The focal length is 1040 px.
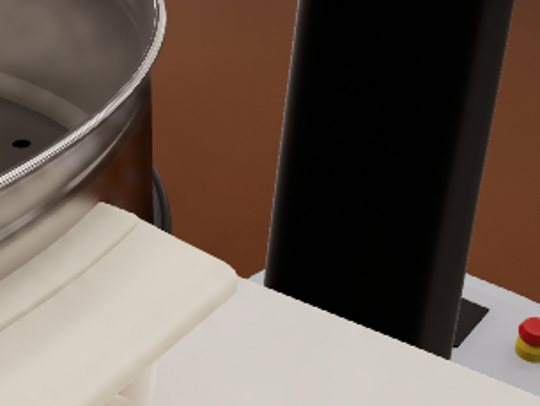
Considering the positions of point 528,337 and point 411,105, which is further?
point 528,337

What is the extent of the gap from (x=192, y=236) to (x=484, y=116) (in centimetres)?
121.6

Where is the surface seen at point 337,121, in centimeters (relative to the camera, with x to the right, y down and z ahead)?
(5.0, -6.1, 77.5)

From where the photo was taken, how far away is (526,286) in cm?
187.7

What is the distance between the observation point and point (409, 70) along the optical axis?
0.731 metres

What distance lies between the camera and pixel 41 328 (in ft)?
0.674

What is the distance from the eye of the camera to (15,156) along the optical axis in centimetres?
37.1

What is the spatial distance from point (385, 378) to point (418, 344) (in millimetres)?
375

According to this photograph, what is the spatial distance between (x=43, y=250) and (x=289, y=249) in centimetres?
62.5

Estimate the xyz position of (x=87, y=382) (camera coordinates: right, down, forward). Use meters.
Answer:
(-0.034, 0.034, 0.195)

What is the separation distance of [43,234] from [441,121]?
1.843 ft

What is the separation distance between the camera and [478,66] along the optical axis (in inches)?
29.90

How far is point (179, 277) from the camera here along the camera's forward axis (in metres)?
0.225

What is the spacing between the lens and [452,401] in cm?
47.9

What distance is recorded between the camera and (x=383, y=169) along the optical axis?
76.8 cm

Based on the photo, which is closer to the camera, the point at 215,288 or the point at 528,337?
the point at 215,288

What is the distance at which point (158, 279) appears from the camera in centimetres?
22.3

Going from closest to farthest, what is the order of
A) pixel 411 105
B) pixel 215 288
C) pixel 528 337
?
pixel 215 288
pixel 411 105
pixel 528 337

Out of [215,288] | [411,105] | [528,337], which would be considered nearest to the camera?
[215,288]

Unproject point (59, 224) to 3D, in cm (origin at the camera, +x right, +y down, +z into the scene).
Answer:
(-4.6, 0.5, 22.7)

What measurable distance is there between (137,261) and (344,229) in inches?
23.01

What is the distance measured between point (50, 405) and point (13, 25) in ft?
0.778
